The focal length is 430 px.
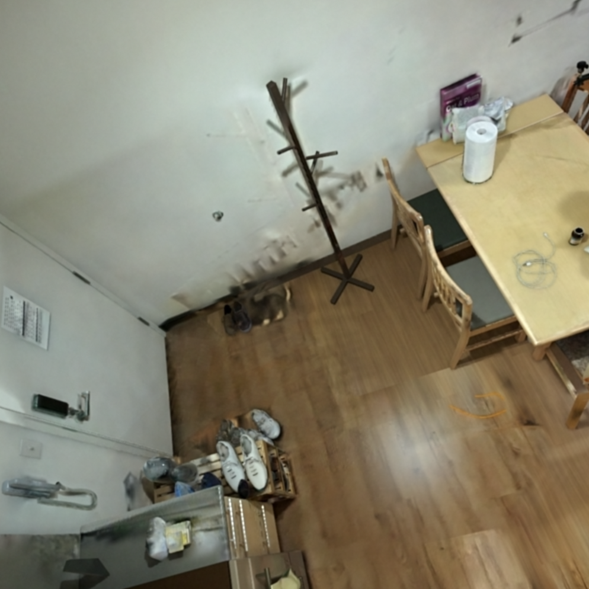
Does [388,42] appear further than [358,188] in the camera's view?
No

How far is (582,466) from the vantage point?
2.21m

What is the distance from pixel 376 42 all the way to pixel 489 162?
0.78 meters

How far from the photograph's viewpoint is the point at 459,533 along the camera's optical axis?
2.23m

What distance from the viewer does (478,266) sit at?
2366mm

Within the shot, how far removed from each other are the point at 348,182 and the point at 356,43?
0.82 metres

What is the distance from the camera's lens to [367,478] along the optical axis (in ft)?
8.12

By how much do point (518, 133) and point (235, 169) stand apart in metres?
1.53

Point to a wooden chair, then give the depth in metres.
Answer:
(473, 302), 2.282 metres

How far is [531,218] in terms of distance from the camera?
208.6 centimetres

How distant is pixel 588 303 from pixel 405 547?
1512 millimetres

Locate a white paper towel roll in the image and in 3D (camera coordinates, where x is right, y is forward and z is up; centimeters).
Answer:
[482, 149], at (89.2, 205.7, 68.6)

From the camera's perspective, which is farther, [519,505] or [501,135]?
[501,135]

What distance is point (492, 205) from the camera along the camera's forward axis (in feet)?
7.15

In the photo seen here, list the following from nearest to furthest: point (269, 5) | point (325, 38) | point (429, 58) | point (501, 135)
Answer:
point (269, 5) < point (325, 38) < point (429, 58) < point (501, 135)

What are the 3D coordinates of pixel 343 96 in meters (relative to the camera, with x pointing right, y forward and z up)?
(0.241, 2.107, 0.961)

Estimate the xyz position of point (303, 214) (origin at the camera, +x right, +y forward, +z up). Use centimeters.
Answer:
(5.5, 271.3, 49.9)

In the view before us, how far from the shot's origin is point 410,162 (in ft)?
8.52

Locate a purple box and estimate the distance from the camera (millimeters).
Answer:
(467,96), 2242 millimeters

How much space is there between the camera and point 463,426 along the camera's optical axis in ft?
8.05
